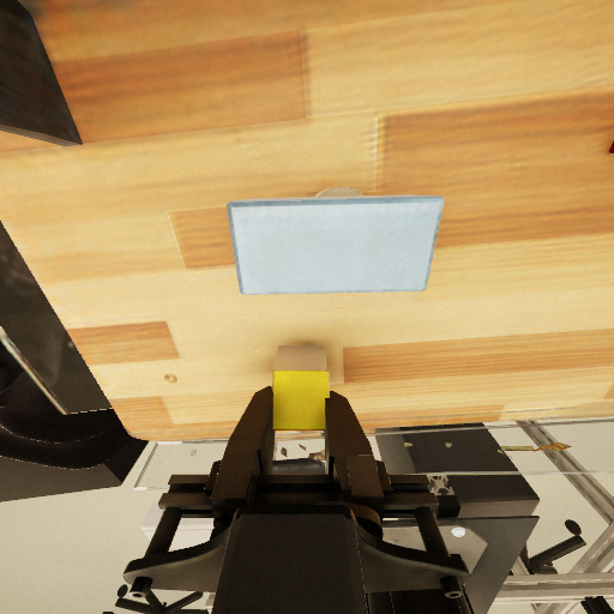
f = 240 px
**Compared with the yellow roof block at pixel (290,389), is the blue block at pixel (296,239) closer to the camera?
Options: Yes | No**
Yes

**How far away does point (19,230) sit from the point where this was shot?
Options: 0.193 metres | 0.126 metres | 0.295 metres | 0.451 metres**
0.126 metres

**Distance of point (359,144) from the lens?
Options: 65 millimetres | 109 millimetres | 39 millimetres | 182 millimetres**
109 millimetres

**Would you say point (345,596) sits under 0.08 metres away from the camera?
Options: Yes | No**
Yes

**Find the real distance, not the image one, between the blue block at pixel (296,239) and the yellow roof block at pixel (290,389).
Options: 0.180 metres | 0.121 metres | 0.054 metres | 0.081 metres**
0.081 metres

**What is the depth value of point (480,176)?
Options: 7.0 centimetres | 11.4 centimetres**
11.4 centimetres

